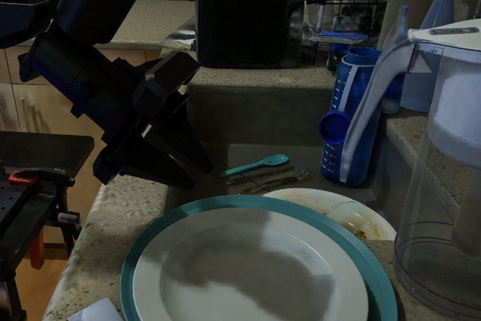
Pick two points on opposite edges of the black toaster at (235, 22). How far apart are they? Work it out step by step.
True span ≈ 25.4 cm
Endpoints: (195, 20), (302, 26)
Apparent span = √((302 − 195)² + (26 − 20)²) = 107 px
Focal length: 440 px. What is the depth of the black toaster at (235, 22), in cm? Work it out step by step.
Distance from the camera = focal length × true span ÷ apparent span = 440 × 25.4 ÷ 107 = 104.4 cm
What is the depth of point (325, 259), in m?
0.456
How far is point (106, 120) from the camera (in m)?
0.423
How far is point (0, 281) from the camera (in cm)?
51.2
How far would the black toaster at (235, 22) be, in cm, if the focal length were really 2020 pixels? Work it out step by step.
Distance from the camera = focal length × true span ÷ apparent span = 2020 × 25.4 ÷ 107 = 479.5 cm
